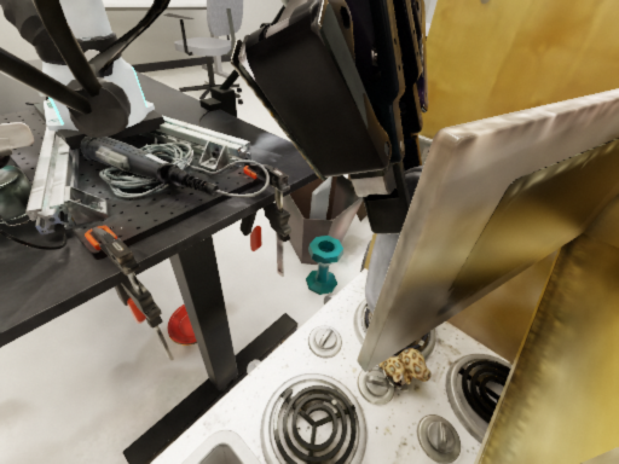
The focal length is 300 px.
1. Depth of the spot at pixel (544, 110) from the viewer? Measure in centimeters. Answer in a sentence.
I'd estimate 12.1 cm.
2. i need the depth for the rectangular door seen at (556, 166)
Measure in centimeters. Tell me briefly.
Around 15.2 cm.
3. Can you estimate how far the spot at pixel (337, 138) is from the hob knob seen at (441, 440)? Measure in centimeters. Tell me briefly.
Around 41.9 cm, point to point.
